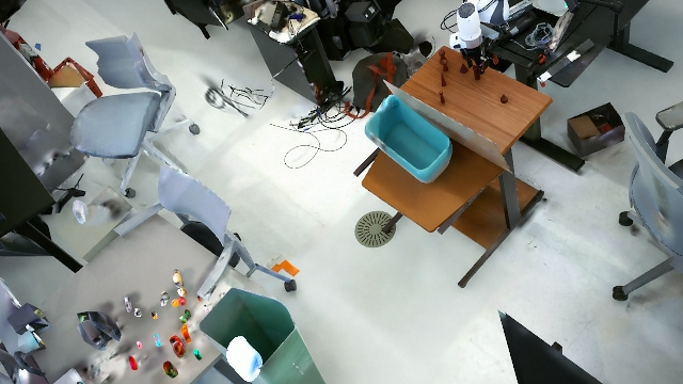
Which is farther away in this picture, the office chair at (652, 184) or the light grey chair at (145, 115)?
the light grey chair

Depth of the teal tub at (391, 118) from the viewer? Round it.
11 feet

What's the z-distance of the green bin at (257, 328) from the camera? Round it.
10 feet

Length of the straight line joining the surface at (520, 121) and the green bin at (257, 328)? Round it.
5 feet

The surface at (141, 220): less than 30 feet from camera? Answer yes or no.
yes

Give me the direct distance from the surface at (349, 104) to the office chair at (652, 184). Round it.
7 feet

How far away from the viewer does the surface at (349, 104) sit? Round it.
14 feet

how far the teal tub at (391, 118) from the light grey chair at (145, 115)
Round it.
5 feet

